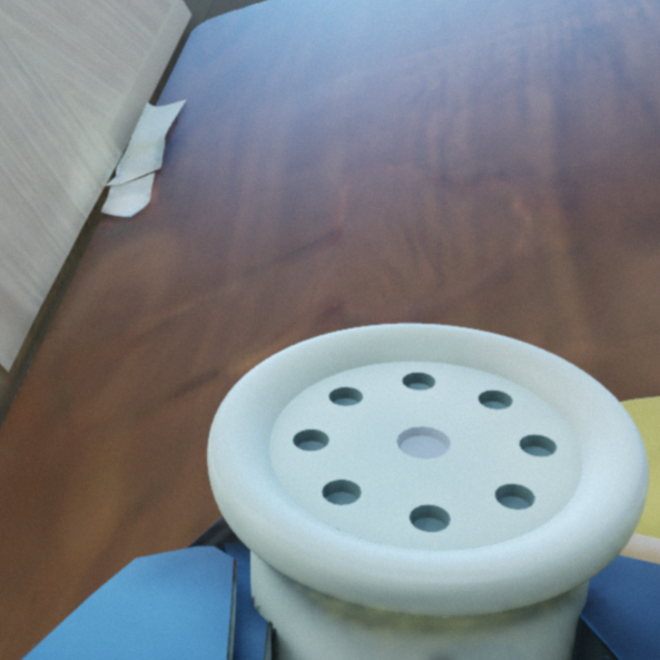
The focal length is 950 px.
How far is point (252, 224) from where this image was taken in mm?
354

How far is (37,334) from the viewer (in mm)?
348

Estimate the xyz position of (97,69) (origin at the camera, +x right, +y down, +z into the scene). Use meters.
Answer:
(-0.107, -0.120, 0.438)

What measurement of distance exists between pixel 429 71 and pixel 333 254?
0.12 meters

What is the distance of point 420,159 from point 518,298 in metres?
0.10

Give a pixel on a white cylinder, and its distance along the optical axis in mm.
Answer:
(466, 453), 66 mm

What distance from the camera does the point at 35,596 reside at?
0.25m

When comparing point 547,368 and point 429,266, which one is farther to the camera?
point 429,266

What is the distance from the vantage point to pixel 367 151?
0.36m

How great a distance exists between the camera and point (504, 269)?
0.925 feet

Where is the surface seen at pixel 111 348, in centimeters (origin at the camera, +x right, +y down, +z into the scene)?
(-7.4, 0.6, 32.4)

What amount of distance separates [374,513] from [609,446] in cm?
1.7

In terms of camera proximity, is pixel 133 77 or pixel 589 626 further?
pixel 133 77

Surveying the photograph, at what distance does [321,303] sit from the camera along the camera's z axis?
11.87 inches

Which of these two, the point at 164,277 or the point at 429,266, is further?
the point at 164,277

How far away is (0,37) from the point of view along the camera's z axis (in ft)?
1.24

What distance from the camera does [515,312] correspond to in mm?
266

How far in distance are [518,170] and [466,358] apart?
10.02 inches
